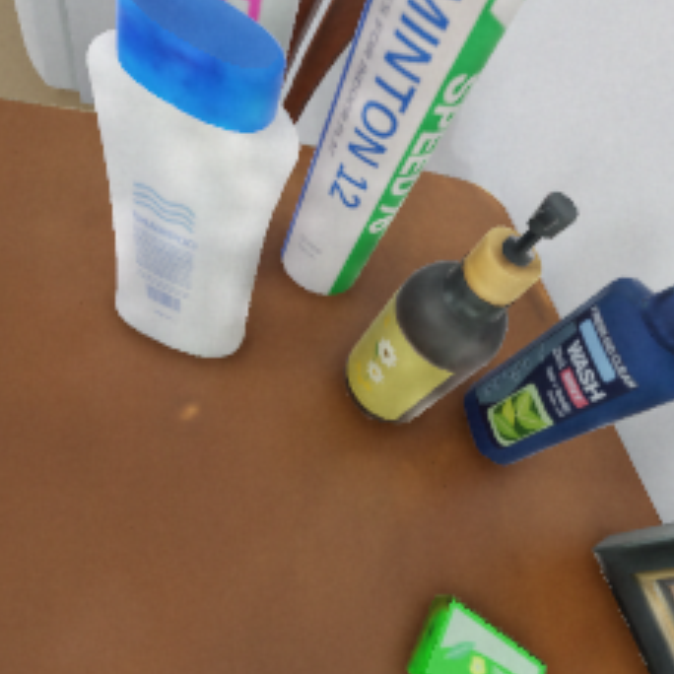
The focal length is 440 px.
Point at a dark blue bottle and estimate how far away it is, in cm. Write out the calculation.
Location: (545, 400)
Endpoints: (541, 336), (603, 425)
Span in pixels = sqrt((603 - 541)^2 + (425 - 336)^2) = 108 px
Real span: about 7.0 cm
Depth = focal length * real span / span in pixels = 440 * 7.0 / 108 = 28.5 cm
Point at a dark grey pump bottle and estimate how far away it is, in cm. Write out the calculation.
Location: (433, 341)
Endpoints: (387, 304), (463, 380)
Span in pixels = sqrt((463 - 387)^2 + (380 - 304)^2) = 107 px
Real span: about 6.7 cm
Depth = focal length * real span / span in pixels = 440 * 6.7 / 107 = 27.6 cm
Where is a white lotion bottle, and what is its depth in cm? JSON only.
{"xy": [181, 51], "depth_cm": 14.5}
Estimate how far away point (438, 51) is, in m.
0.210
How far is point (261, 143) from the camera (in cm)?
17.4
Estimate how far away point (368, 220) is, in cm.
30.6
